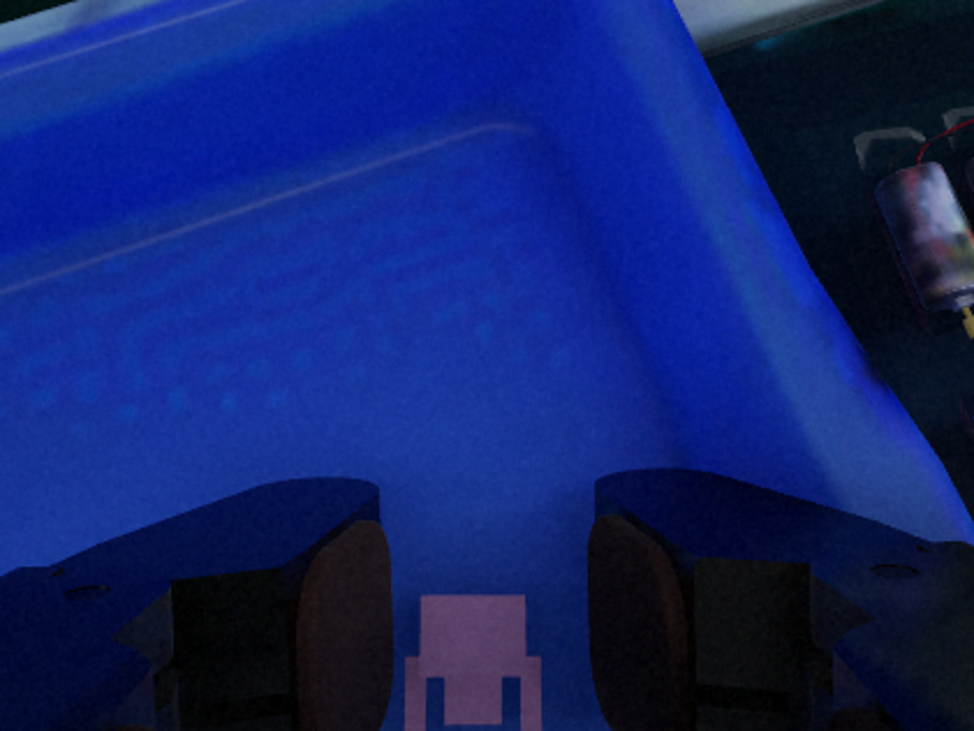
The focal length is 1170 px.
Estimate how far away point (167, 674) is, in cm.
13.2
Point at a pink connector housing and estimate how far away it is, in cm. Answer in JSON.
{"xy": [484, 644], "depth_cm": 18.0}
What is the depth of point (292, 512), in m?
0.162
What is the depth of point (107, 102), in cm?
19.1
